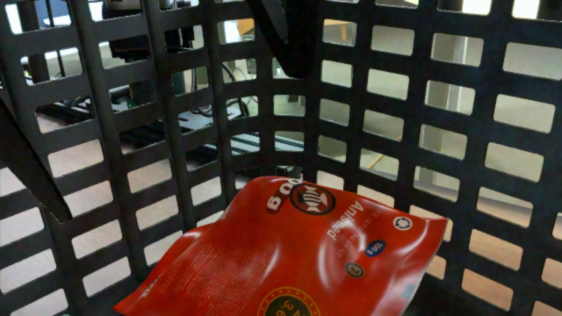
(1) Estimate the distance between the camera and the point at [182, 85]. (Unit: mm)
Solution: 568 mm
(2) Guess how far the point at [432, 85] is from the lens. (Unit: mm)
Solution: 1544 mm
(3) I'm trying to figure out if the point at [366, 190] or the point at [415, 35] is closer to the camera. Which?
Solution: the point at [415, 35]
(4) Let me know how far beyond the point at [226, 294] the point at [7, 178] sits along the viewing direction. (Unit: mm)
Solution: 309 mm
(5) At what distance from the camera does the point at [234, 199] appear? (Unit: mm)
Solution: 244 mm
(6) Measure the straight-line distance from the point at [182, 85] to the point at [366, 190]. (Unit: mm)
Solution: 243 mm
